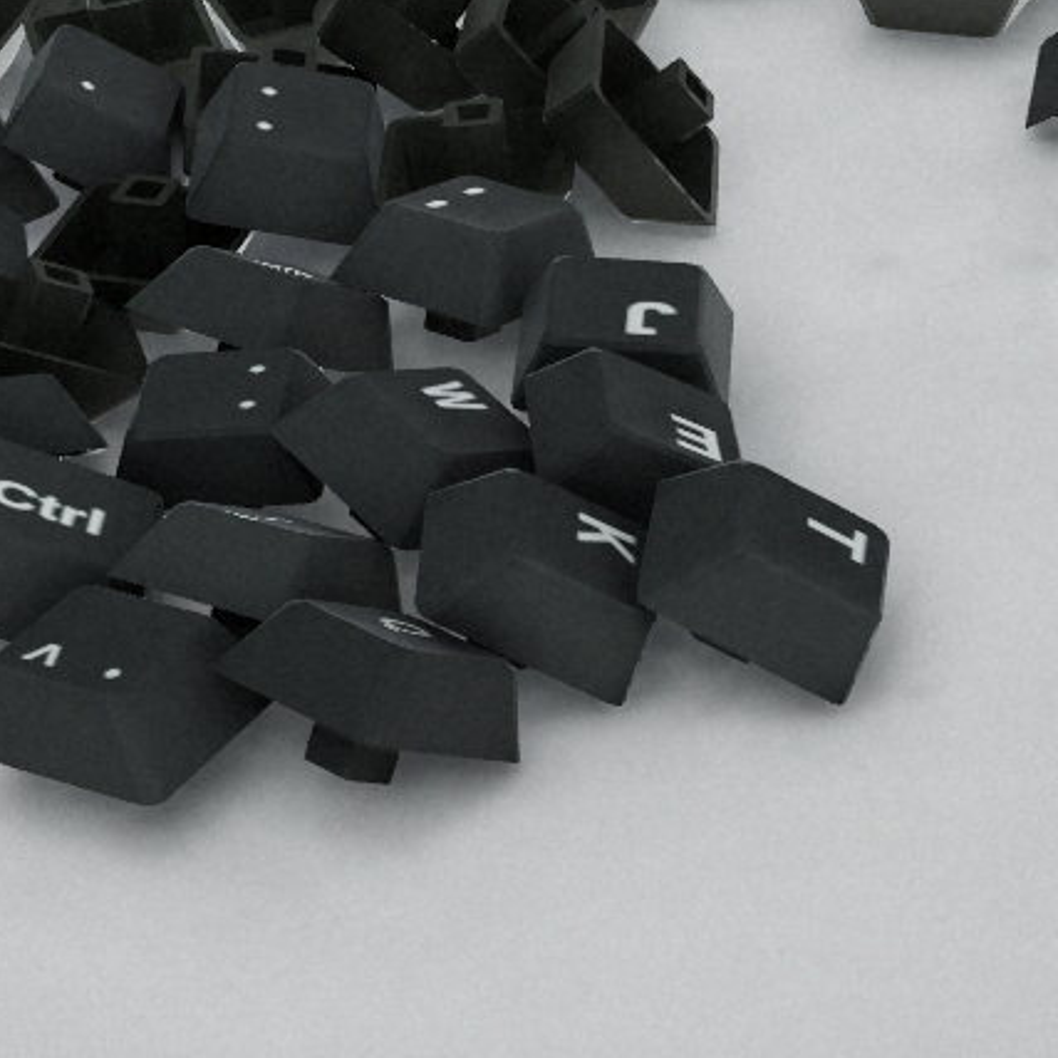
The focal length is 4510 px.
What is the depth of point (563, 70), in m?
0.423
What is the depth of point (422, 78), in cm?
44.0
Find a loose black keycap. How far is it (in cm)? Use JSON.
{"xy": [358, 667], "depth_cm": 34.0}
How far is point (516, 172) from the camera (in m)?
0.431
